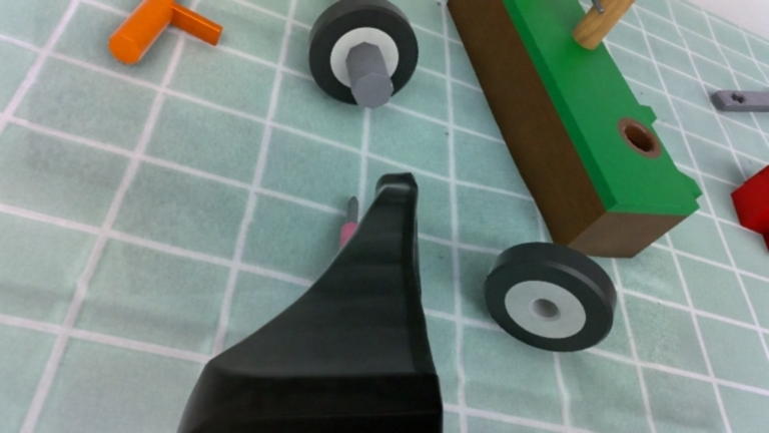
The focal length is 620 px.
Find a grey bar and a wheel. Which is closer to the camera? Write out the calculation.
Grey bar: at (735, 100), depth: about 49.5 cm
Wheel: at (537, 295), depth: about 24.3 cm
Depths: 24.3 < 49.5
Closer: wheel
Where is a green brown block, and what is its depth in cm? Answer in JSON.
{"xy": [511, 50], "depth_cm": 34.0}
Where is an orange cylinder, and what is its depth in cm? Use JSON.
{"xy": [141, 20], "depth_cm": 26.4}
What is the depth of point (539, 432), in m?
0.243
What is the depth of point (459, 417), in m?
0.233
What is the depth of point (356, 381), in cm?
5.1
